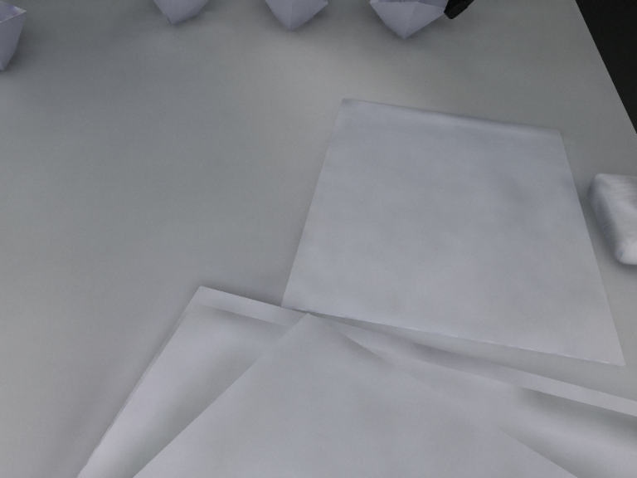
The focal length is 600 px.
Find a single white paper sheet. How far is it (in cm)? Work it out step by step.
Location: (459, 221)
Endpoints: (312, 199), (593, 248)
Size in the image = sqrt((593 - 312)^2 + (248 - 199)^2) = 285 px
Real size: about 21.8 cm
Depth = focal length * real size / size in the image = 600 * 21.8 / 285 = 45.9 cm
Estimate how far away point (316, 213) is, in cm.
46.7
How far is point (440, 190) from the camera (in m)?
0.501
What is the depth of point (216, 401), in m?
0.331
